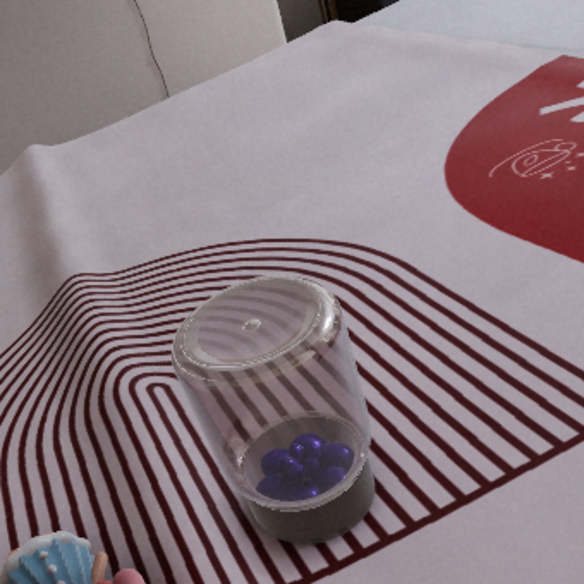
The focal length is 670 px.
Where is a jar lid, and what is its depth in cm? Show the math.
Location: (313, 524)
Endpoints: (263, 527), (374, 491)
Span in the image = √((374 − 263)² + (527 − 491)²) = 117 px
Actual span ≈ 3.1 cm
Distance from the camera = focal length × actual span ÷ span in the image = 670 × 3.1 ÷ 117 = 17.8 cm
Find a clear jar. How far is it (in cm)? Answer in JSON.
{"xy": [277, 382], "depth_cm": 13.9}
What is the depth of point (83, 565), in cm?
17.7
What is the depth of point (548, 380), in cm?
19.4
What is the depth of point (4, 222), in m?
0.46
